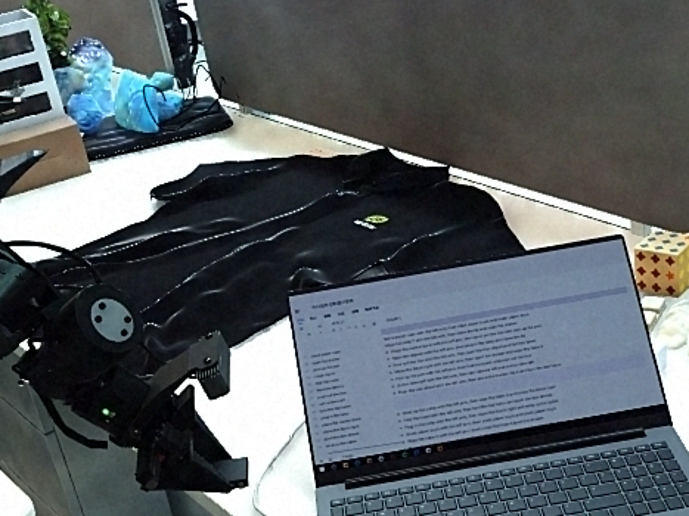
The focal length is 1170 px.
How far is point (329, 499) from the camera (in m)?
1.10
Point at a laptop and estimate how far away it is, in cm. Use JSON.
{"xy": [435, 507], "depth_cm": 106.8}
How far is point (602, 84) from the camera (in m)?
1.48
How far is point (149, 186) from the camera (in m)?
1.98
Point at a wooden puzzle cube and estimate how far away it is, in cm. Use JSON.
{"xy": [679, 270], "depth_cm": 136.1}
